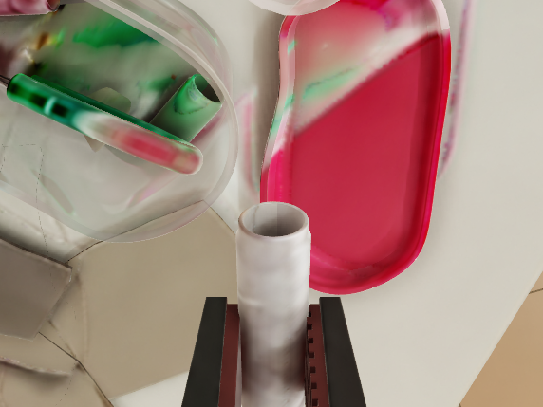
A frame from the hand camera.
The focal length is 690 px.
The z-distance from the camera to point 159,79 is 22.3 cm.
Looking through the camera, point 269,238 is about 13.2 cm away.
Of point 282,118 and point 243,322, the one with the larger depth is point 282,118.
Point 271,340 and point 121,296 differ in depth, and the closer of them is point 271,340.
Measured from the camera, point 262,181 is 24.2 cm away.
